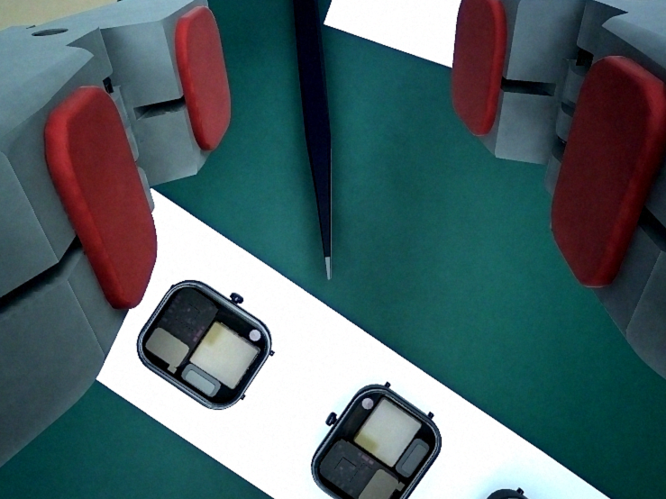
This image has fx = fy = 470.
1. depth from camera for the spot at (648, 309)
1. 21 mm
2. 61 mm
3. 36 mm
2.
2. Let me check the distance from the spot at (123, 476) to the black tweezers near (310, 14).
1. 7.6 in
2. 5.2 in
1.
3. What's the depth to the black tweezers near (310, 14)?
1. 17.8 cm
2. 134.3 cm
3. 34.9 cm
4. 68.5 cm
1.
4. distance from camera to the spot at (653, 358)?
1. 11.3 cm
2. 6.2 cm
2.
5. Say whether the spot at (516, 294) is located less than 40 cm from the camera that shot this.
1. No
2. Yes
2.
